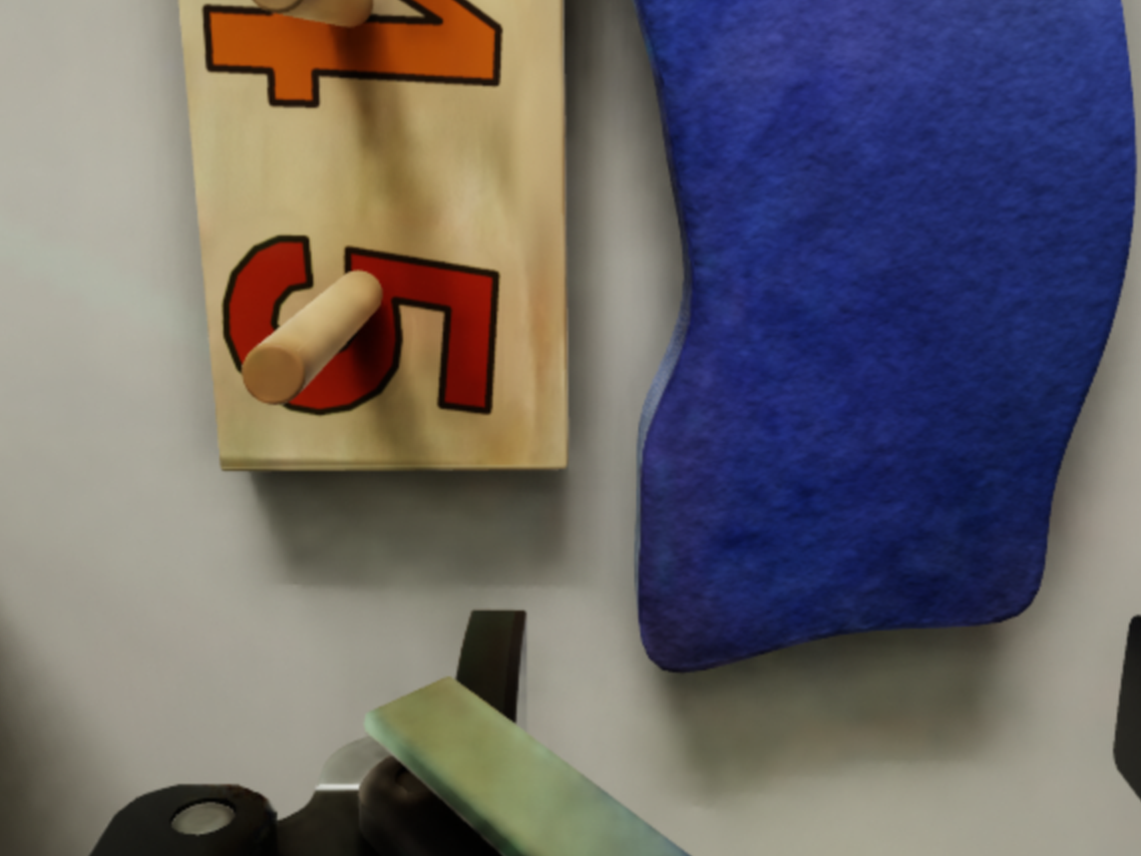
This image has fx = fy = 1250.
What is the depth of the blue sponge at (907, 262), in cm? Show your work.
Physical span ≈ 6.3 cm
Opposite edges: (684, 268), (1128, 257)
Apparent span = sqrt((1128 - 684)^2 + (268 - 257)^2) = 444 px
Depth = focal length * physical span / apparent span = 1250 * 6.3 / 444 = 17.7 cm
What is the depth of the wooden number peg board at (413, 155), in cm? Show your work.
Physical span ≈ 5.3 cm
Opposite edges: (193, 158), (566, 154)
Apparent span = sqrt((566 - 193)^2 + (158 - 154)^2) = 373 px
Depth = focal length * physical span / apparent span = 1250 * 5.3 / 373 = 17.8 cm
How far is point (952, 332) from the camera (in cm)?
17.9
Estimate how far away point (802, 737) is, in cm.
21.7
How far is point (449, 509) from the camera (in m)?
0.206
